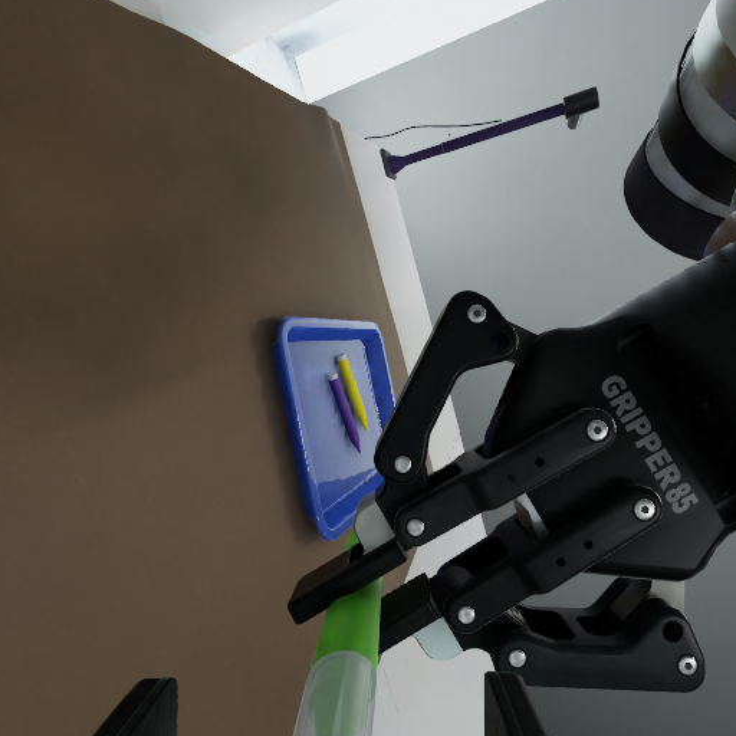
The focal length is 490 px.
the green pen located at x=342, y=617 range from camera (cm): 12.6
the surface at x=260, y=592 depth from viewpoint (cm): 47.4
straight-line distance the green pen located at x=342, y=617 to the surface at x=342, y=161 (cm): 91.4
